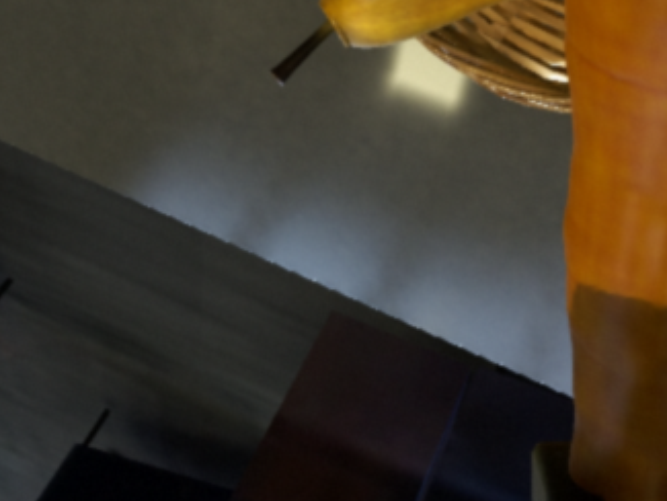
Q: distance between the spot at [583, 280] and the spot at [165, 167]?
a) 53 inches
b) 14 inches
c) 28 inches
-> b
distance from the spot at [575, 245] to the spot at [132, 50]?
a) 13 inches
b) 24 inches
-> a
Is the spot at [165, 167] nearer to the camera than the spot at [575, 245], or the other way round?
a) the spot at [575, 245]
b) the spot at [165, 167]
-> a
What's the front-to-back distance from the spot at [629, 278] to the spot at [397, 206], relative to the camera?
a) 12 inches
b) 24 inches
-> a
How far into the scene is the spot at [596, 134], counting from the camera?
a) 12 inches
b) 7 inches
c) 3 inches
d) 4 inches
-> d
